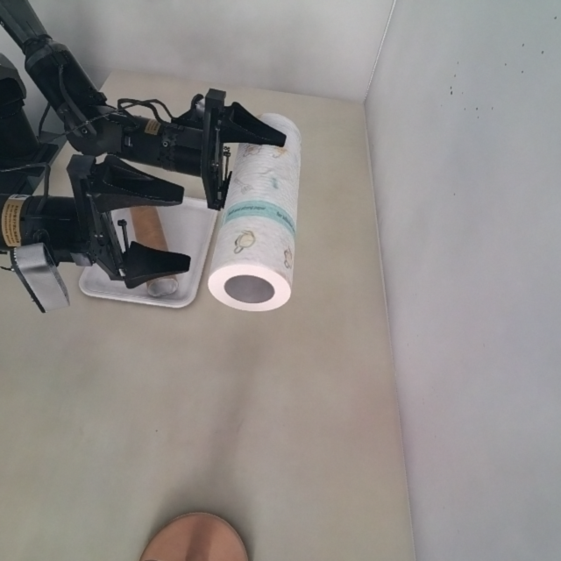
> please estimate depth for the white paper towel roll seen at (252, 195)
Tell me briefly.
Somewhere near 0.402 metres.
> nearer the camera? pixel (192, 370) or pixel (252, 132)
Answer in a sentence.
Pretty sure it's pixel (252, 132).
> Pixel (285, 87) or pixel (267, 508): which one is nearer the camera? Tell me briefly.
Should be pixel (267, 508).
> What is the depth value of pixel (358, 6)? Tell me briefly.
Maybe 0.938 metres.
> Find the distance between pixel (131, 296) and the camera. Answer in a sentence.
Its depth is about 0.658 metres.
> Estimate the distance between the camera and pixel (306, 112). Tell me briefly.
Roughly 1.070 metres from the viewpoint.
